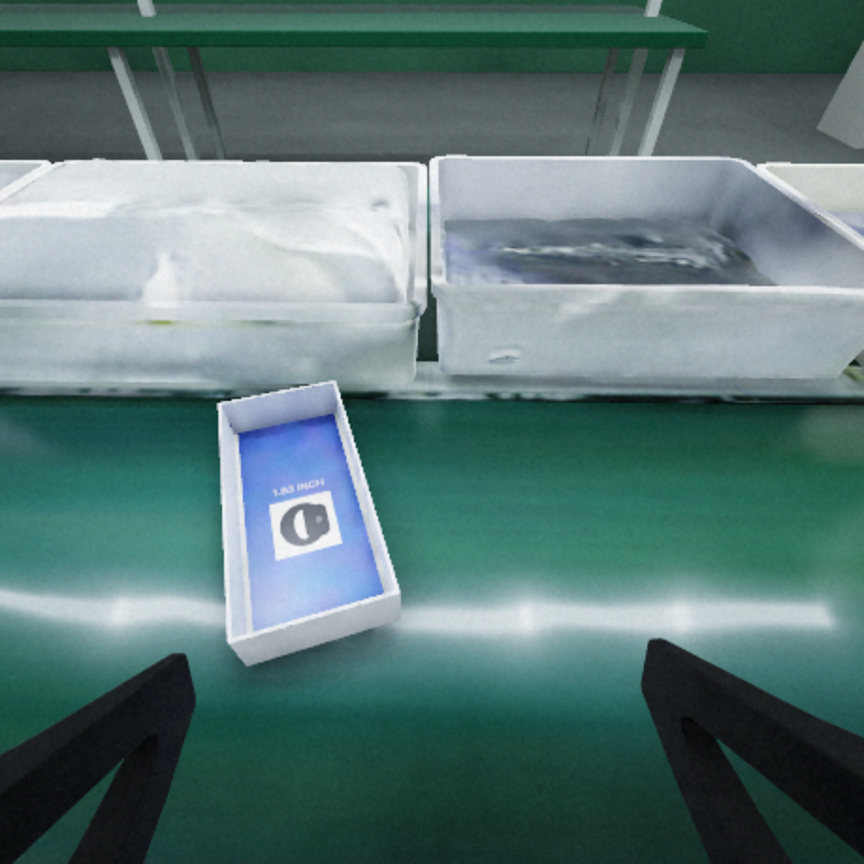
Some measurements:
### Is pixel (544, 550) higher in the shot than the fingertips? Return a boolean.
True.

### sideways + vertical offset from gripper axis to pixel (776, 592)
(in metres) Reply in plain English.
To center pixel (776, 592) on the tool axis, the gripper moves 0.174m to the right and 0.058m down.

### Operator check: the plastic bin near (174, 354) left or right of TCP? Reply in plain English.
The plastic bin near (174, 354) is positioned to the gripper's left.

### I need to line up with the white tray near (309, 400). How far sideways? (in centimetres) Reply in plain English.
The TCP must translate sideways to align with the white tray near (309, 400), by 6.2cm to the left.

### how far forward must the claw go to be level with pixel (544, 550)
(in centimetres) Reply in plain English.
The fingertips would come level with pixel (544, 550) after a forward move of 12.5cm.

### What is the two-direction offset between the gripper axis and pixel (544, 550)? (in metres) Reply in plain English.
To line the gripper up with pixel (544, 550) in its own frame, it should move 0.068m to the right and 0.048m down.

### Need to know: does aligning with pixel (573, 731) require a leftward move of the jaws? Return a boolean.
False

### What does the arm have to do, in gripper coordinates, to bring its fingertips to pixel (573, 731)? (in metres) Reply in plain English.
In the gripper's own frame, the offset from the fingertips to pixel (573, 731) is 0.062m to the right, 0.086m down and 0.055m forward.

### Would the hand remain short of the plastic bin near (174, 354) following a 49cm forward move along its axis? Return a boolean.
False

